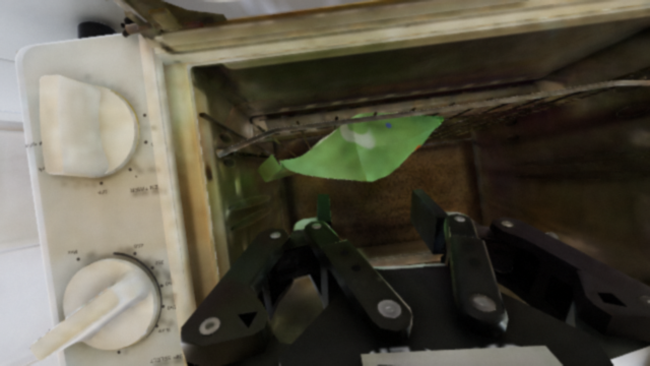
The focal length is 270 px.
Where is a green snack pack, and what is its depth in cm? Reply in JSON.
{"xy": [393, 143], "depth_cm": 14.1}
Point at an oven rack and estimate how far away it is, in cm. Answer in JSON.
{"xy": [409, 113], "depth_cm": 13.7}
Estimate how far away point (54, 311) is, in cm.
11.8
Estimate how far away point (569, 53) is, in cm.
17.7
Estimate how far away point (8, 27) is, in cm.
13.6
